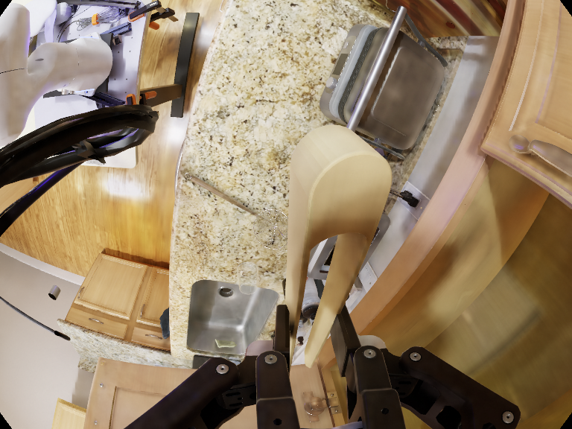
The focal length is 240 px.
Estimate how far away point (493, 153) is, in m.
0.161
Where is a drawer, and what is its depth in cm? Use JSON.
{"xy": [108, 325], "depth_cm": 121.4}
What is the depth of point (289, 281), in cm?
10.2
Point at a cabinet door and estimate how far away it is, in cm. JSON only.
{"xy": [121, 290], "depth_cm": 149.6}
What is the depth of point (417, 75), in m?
0.451
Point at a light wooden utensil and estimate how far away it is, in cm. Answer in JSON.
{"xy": [339, 175], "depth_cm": 5.5}
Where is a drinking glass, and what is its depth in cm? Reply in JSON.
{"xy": [244, 275], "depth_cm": 82.8}
